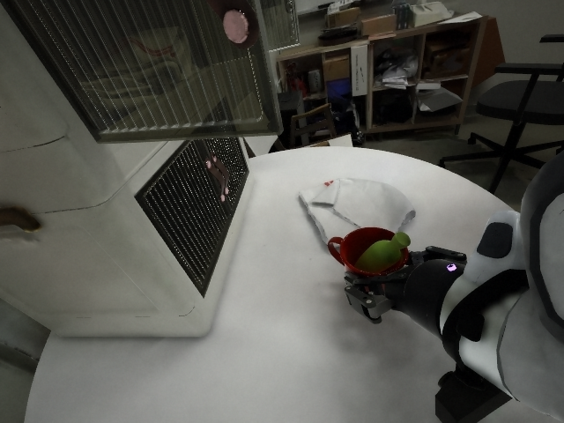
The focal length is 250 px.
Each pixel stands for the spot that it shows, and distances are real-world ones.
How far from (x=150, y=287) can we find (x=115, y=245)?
0.079m

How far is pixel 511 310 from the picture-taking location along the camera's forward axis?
166mm

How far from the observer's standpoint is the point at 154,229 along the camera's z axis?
31.0 centimetres

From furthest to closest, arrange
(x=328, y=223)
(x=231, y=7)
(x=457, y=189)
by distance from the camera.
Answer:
(x=457, y=189) > (x=328, y=223) > (x=231, y=7)

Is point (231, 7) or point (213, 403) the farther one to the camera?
point (213, 403)

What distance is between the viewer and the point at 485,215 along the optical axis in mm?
494

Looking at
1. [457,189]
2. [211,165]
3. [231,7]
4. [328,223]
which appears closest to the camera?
[231,7]

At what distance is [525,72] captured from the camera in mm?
1137

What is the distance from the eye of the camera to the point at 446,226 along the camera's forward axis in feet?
1.609

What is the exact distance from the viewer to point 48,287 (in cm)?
35.5

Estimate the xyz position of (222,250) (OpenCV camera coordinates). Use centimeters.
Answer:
(-11.5, 7.6, 49.1)

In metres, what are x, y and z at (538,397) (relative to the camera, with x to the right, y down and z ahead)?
(0.151, 0.109, 0.150)

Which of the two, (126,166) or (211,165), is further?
(211,165)

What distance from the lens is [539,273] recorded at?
12.9 cm

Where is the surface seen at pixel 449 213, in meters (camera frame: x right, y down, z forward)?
(0.340, 0.004, 0.515)

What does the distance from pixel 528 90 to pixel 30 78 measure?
5.618ft

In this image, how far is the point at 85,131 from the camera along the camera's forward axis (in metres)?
0.231

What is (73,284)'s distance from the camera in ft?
1.126

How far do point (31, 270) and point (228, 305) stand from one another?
27.4cm

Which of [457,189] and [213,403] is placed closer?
[213,403]

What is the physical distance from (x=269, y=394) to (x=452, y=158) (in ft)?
6.398

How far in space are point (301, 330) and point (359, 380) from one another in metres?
0.100

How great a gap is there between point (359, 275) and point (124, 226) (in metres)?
0.294
